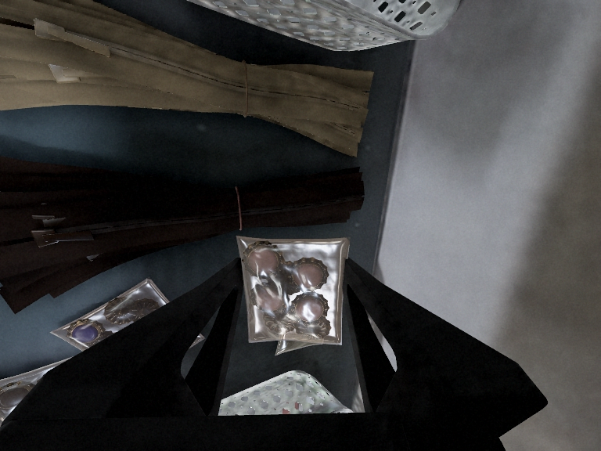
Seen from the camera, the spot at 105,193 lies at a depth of 11.9 cm.
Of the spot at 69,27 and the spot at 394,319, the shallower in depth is the spot at 394,319.
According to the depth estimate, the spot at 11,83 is 9.7 cm from the camera.
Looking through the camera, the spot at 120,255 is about 13.5 cm away.
